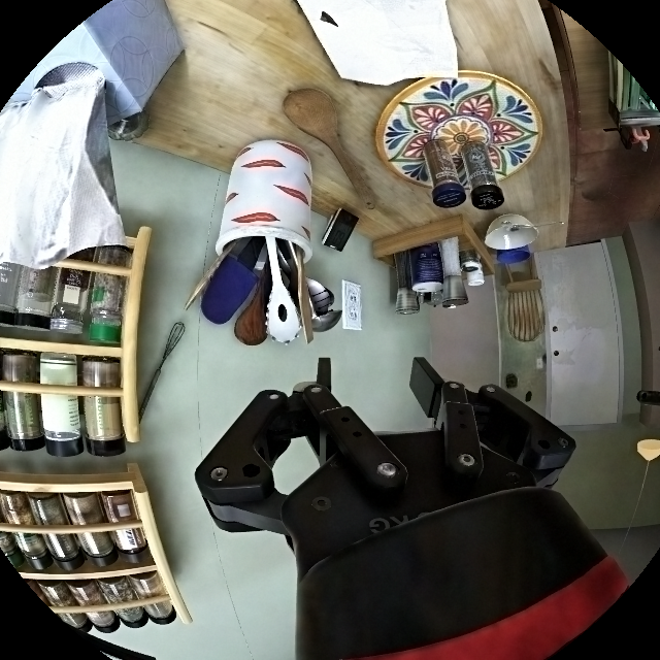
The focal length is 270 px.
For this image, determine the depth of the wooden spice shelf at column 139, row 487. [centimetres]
21.4 centimetres
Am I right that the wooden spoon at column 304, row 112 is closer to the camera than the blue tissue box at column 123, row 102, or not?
no
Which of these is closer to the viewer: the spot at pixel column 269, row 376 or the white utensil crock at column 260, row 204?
the white utensil crock at column 260, row 204
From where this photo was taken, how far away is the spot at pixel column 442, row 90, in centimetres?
22.0 centimetres
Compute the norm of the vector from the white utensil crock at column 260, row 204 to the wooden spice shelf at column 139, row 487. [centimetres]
37.3 centimetres
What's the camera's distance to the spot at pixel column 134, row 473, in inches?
9.5 inches
